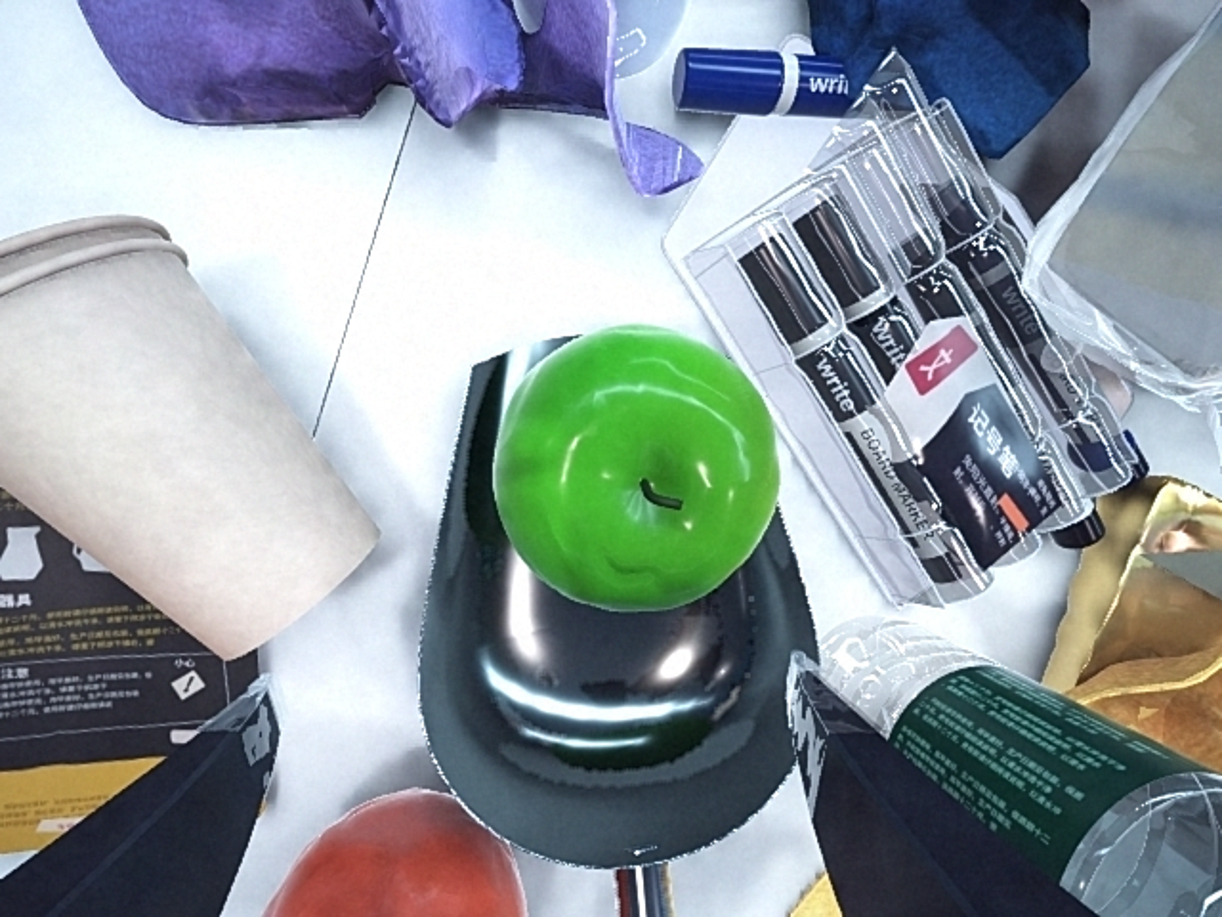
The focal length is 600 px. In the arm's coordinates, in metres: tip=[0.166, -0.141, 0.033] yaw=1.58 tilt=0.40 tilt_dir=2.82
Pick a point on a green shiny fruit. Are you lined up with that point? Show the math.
Green shiny fruit: at (686, 440)
Spot straight below the gripper: (523, 558)
Offset right in the image ≈ 0.040 m
Offset up in the image ≈ 0.043 m
Image right, in the arm's axes = (cos(yaw), sin(yaw)) = (cos(1.58), sin(1.58)) = (-0.009, 1.000)
Image up, in the arm's axes = (-sin(yaw), cos(yaw)) = (-1.000, -0.009)
Move = offset right × image right + offset up × image up = 0.040 × (-0.009, 1.000) + 0.043 × (-1.000, -0.009) = (-0.043, 0.040) m
New position = tip + move = (0.166, -0.141) + (-0.043, 0.040) = (0.123, -0.101) m
Distance to move = √((-0.043)² + 0.040²) = 0.059 m
Lined up (within 0.02 m)? 0.059 ≥ 0.02, so no
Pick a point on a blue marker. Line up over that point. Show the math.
Blue marker: at (810, 90)
Spot straight below the gripper: (523, 558)
Offset right in the image ≈ 0.102 m
Offset up in the image ≈ 0.157 m
Image right, in the arm's axes = (cos(yaw), sin(yaw)) = (cos(1.58), sin(1.58)) = (-0.009, 1.000)
Image up, in the arm's axes = (-sin(yaw), cos(yaw)) = (-1.000, -0.009)
Move = offset right × image right + offset up × image up = 0.102 × (-0.009, 1.000) + 0.157 × (-1.000, -0.009) = (-0.158, 0.101) m
New position = tip + move = (0.166, -0.141) + (-0.158, 0.101) = (0.008, -0.040) m
Distance to move = √((-0.158)² + 0.101²) = 0.188 m
Lined up before the move (within 0.02 m)? 0.188 ≥ 0.02, so no
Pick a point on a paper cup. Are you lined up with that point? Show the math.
Paper cup: at (27, 249)
Spot straight below the gripper: (523, 558)
Offset right in the image ≈ -0.100 m
Offset up in the image ≈ 0.088 m
Image right, in the arm's axes = (cos(yaw), sin(yaw)) = (cos(1.58), sin(1.58)) = (-0.009, 1.000)
Image up, in the arm's axes = (-sin(yaw), cos(yaw)) = (-1.000, -0.009)
Move = offset right × image right + offset up × image up = -0.100 × (-0.009, 1.000) + 0.088 × (-1.000, -0.009) = (-0.087, -0.101) m
New position = tip + move = (0.166, -0.141) + (-0.087, -0.101) = (0.079, -0.242) m
Distance to move = √((-0.087)² + (-0.101)²) = 0.133 m
Lined up (within 0.02 m)? 0.133 ≥ 0.02, so no
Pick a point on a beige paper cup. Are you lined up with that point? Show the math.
Beige paper cup: at (149, 375)
Spot straight below the gripper: (523, 558)
Offset right in the image ≈ -0.083 m
Offset up in the image ≈ 0.062 m
Image right, in the arm's axes = (cos(yaw), sin(yaw)) = (cos(1.58), sin(1.58)) = (-0.009, 1.000)
Image up, in the arm's axes = (-sin(yaw), cos(yaw)) = (-1.000, -0.009)
Move = offset right × image right + offset up × image up = -0.083 × (-0.009, 1.000) + 0.062 × (-1.000, -0.009) = (-0.061, -0.084) m
New position = tip + move = (0.166, -0.141) + (-0.061, -0.084) = (0.105, -0.225) m
Distance to move = √((-0.061)² + (-0.084)²) = 0.104 m
Lined up (within 0.02 m)? 0.104 ≥ 0.02, so no
